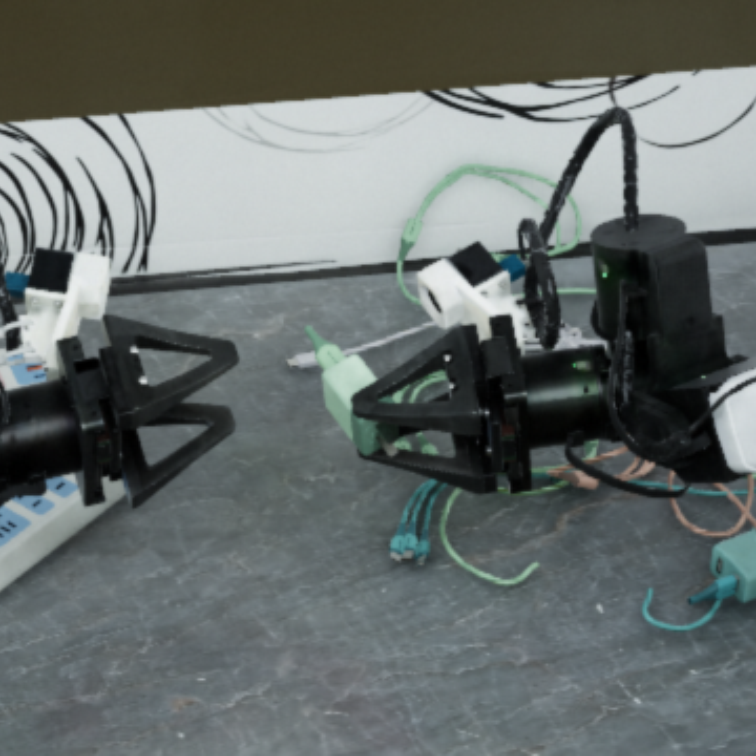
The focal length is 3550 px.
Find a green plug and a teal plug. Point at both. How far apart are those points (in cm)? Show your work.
Green plug: pixel (345, 376), depth: about 212.4 cm
Teal plug: pixel (748, 555), depth: about 236.8 cm
Offset across the image: about 29.4 cm
Depth offset = 236.8 - 212.4 = 24.4 cm
Distance = sqrt(offset across the image^2 + depth offset^2) = sqrt(29.4^2 + 24.4^2) = 38.2 cm
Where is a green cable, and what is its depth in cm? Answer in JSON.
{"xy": [416, 223], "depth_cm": 265.1}
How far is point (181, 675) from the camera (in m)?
2.290
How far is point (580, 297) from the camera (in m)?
2.628
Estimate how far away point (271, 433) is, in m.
2.486
